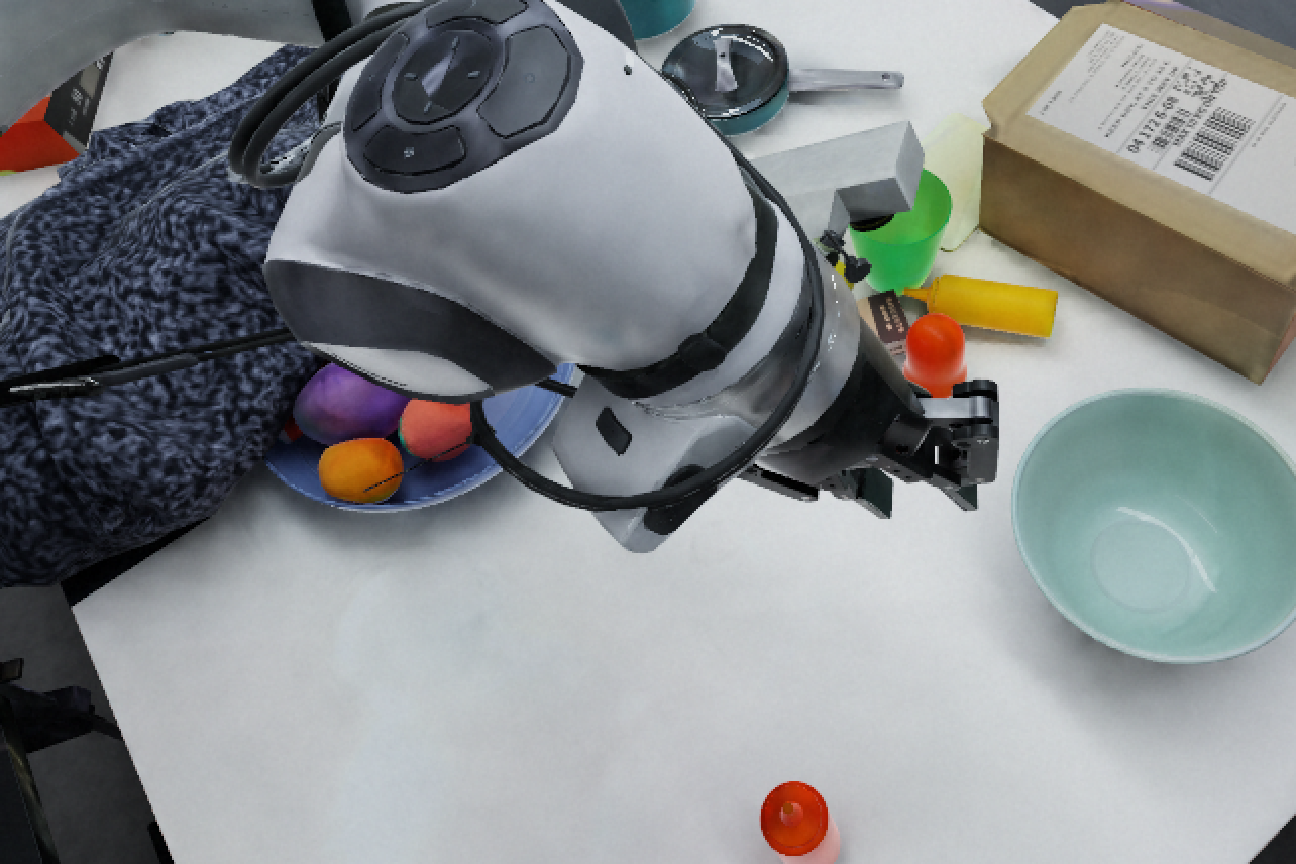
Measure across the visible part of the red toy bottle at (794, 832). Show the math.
True size ≈ 3.4 cm
Edge pixels: (769, 845), (831, 814)
Size in the image = √((831 − 769)² + (845 − 814)²) = 69 px
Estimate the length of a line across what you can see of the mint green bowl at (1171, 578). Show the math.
True size ≈ 16.2 cm
Edge pixels: (1166, 387), (1166, 664)
Size in the image = 664 − 387 = 277 px
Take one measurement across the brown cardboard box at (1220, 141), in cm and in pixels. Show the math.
True size ≈ 22.1 cm
Edge pixels: (1126, 311), (1275, 42)
Size in the image = √((1275 − 1126)² + (311 − 42)²) = 308 px
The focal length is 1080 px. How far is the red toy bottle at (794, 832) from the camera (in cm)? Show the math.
Depth = focal length × true size / size in the image = 1080 × 3.4 / 69 = 53.2 cm
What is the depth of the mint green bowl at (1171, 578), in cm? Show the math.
Depth = focal length × true size / size in the image = 1080 × 16.2 / 277 = 63.2 cm
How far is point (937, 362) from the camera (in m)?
0.730
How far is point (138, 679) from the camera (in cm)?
72.0
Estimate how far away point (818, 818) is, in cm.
54.0
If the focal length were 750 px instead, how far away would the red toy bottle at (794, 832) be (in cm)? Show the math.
Depth = focal length × true size / size in the image = 750 × 3.4 / 69 = 37.0 cm
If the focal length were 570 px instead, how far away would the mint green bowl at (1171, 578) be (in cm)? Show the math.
Depth = focal length × true size / size in the image = 570 × 16.2 / 277 = 33.3 cm
